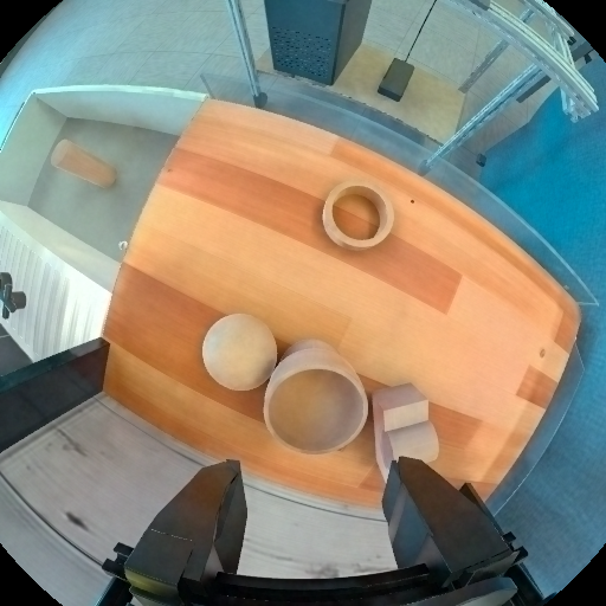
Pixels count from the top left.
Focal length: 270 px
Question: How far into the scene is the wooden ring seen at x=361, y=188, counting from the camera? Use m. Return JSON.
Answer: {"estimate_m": 0.145}

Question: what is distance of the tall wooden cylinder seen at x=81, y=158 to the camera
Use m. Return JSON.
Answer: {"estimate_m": 0.176}

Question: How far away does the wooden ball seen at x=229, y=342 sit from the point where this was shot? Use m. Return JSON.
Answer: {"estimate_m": 0.122}

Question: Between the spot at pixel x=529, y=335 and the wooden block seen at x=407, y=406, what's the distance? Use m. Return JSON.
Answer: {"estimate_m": 0.135}

